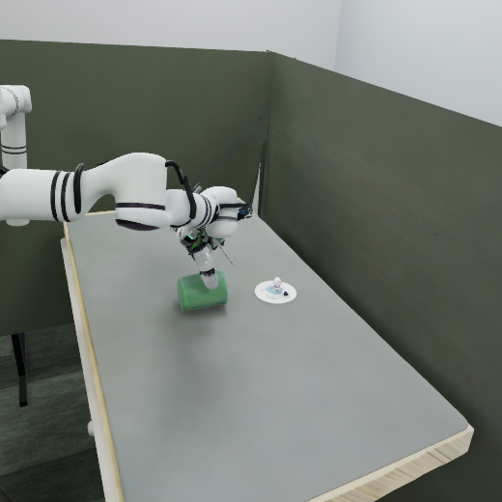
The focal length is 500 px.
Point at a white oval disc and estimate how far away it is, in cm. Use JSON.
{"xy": [268, 290], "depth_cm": 129.5}
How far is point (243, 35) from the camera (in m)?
2.478
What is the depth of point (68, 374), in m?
2.038
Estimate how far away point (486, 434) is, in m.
1.173
